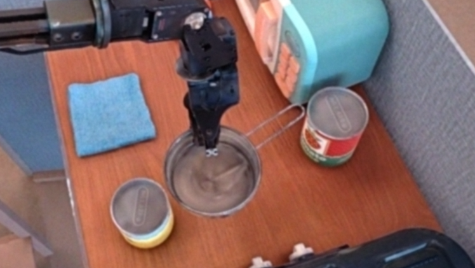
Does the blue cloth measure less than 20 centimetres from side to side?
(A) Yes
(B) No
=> A
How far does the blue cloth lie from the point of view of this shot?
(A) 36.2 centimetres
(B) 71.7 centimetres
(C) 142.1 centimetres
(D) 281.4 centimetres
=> B
